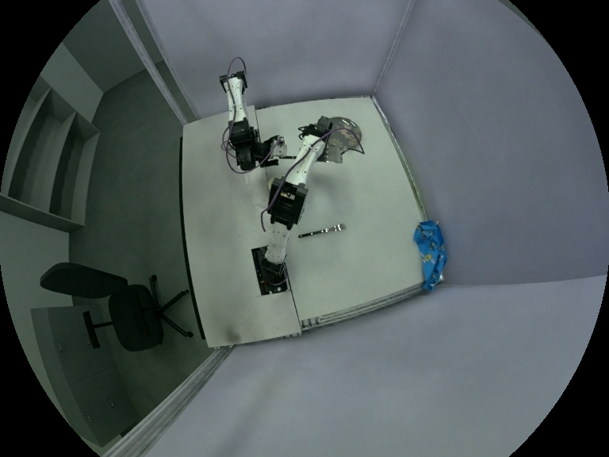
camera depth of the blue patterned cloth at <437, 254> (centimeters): 85.7
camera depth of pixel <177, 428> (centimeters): 24.2
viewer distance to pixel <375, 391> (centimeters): 32.5
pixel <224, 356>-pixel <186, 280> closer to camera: pixel <224, 356>
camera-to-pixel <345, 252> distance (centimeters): 89.8
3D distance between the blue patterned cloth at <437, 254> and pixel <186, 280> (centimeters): 179.1
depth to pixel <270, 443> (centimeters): 22.3
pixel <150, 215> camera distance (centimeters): 165.2
